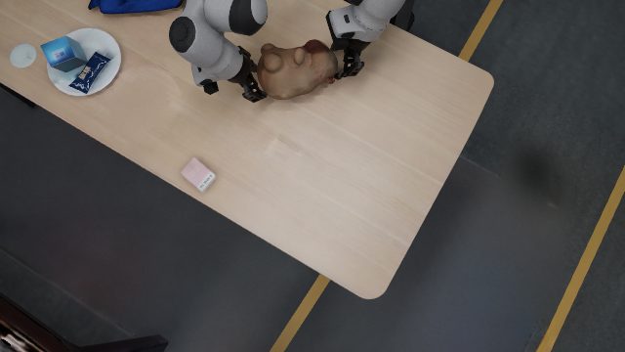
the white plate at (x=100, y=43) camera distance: 1.41m
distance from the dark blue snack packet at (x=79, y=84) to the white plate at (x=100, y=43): 0.14m
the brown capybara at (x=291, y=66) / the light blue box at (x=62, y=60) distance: 0.61m
